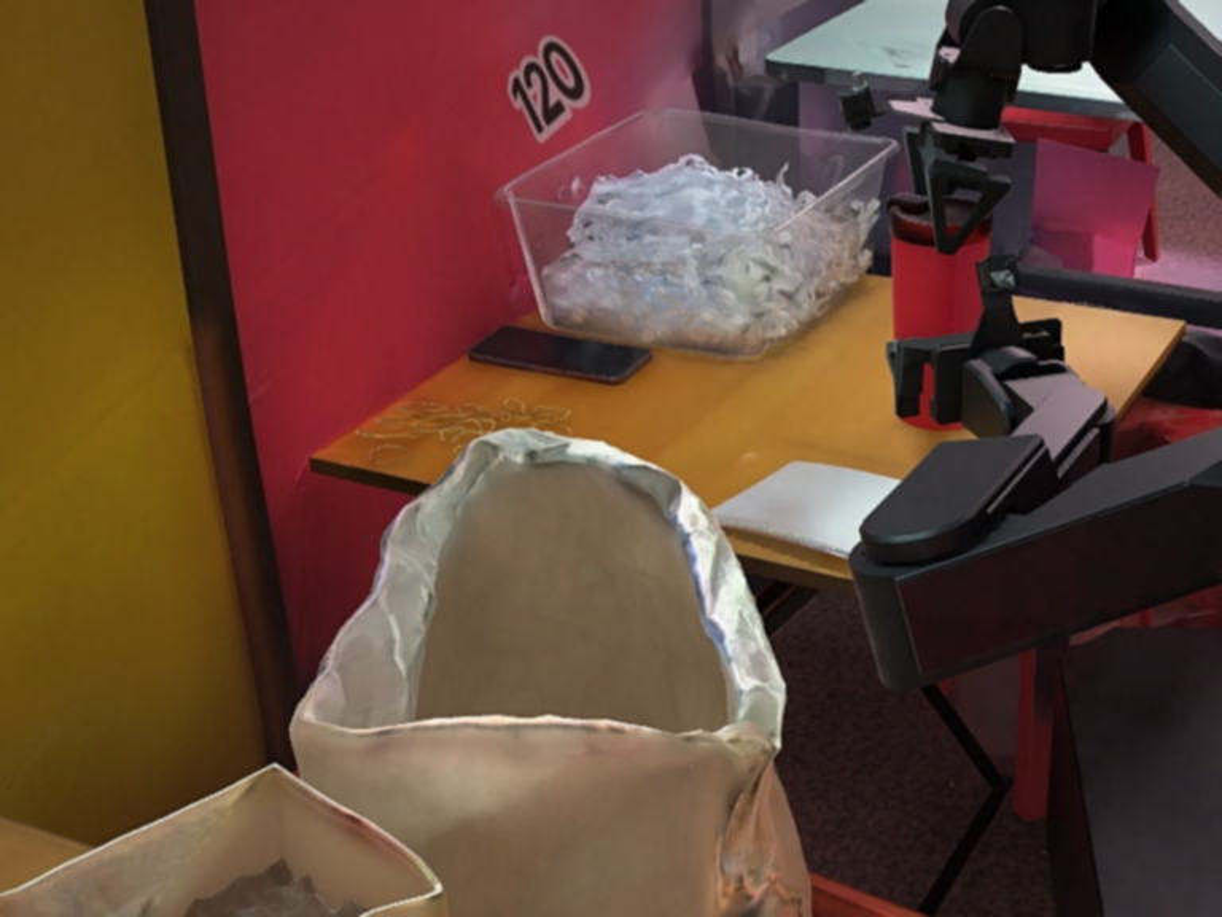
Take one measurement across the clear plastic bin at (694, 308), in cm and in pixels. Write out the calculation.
Physical size ≈ 37.7 cm
Edge pixels: (493, 202), (862, 255)
Size in the image = √((862 - 493)² + (255 - 202)²) = 373 px
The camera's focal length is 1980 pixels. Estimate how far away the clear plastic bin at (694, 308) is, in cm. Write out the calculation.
Depth = focal length × physical size / size in the image = 1980 × 37.7 / 373 = 200.1 cm
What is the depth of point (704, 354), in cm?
185.9
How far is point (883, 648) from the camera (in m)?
1.271
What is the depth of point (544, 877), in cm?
113.4
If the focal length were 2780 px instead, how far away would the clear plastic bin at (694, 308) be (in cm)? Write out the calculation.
Depth = focal length × physical size / size in the image = 2780 × 37.7 / 373 = 281.0 cm
